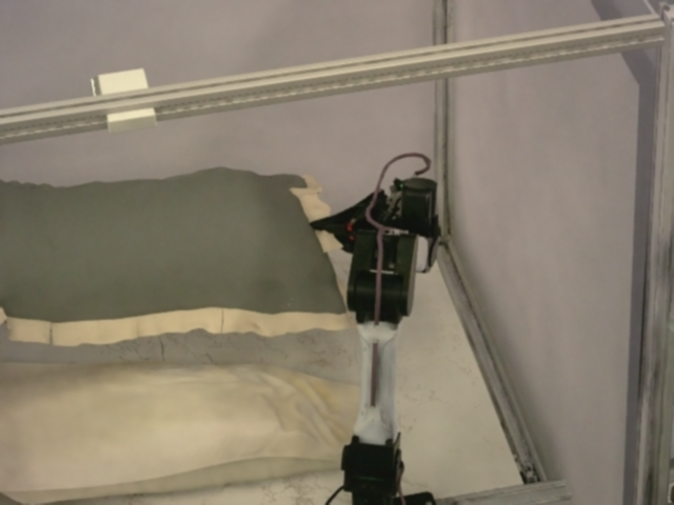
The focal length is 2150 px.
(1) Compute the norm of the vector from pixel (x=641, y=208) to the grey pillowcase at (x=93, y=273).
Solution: 0.95 meters
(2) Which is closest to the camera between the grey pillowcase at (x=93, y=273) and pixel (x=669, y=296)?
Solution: pixel (x=669, y=296)
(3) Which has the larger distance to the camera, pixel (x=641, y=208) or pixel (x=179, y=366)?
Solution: pixel (x=179, y=366)
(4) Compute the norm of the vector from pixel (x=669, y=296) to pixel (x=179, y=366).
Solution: 1.04 meters
